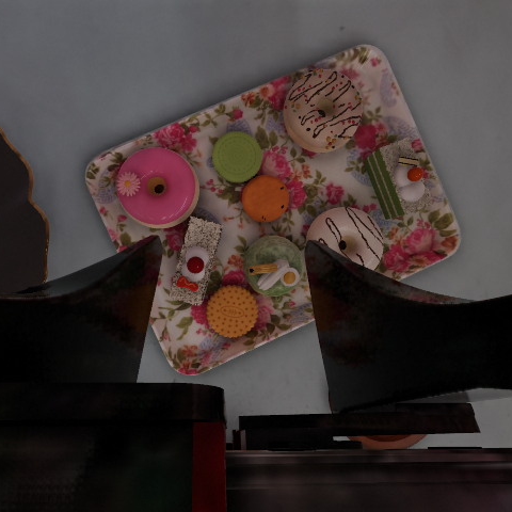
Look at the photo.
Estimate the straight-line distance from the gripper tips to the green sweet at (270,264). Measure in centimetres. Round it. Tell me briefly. I estimate 10 centimeters.
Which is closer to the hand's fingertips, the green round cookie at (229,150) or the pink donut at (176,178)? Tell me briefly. The pink donut is the nearer one.
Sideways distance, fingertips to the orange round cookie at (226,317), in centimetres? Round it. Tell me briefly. Should be 1 centimeter left.
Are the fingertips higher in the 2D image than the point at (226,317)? Yes.
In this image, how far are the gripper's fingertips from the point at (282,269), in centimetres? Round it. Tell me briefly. About 10 centimeters.
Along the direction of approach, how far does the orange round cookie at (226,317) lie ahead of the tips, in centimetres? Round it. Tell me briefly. 1 centimeter or so.
